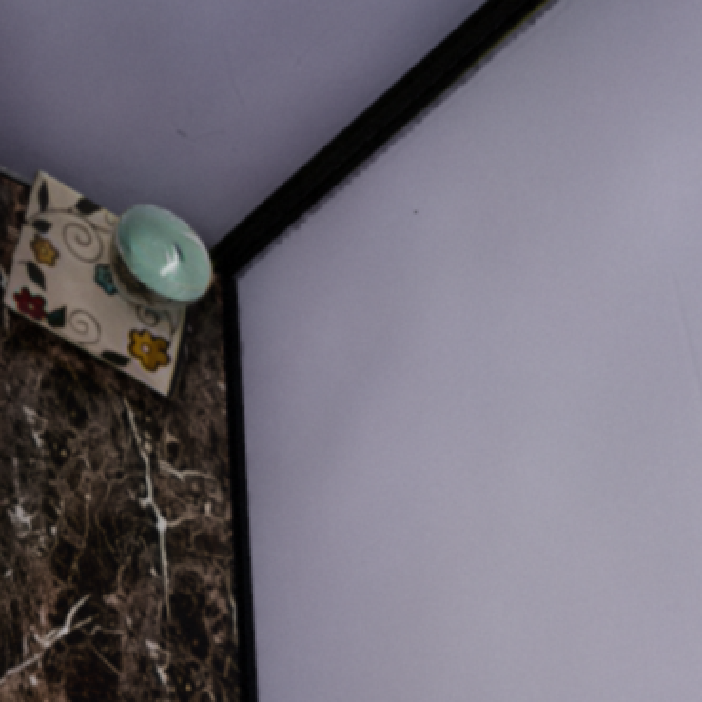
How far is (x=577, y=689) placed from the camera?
1386 millimetres

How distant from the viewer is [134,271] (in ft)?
6.056

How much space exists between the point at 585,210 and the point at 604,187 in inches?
1.05

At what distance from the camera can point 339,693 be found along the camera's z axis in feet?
5.301

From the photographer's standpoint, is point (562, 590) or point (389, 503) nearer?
point (562, 590)

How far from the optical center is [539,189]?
1643 mm

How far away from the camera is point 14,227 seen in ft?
5.851

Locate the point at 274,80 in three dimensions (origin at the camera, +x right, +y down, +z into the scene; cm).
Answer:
(-7.9, -28.0, 181.6)

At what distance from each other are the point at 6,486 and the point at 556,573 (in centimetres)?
50.9

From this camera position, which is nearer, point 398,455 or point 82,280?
point 398,455

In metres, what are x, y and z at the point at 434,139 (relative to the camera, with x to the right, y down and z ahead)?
(0.086, -0.217, 1.808)

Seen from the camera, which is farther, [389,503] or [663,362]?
[389,503]

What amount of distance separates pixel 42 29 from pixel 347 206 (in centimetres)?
38.0

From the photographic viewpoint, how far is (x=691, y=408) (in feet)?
4.577

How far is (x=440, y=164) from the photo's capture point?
1.784m

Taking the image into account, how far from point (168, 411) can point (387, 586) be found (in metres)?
0.322

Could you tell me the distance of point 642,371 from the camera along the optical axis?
57.18 inches
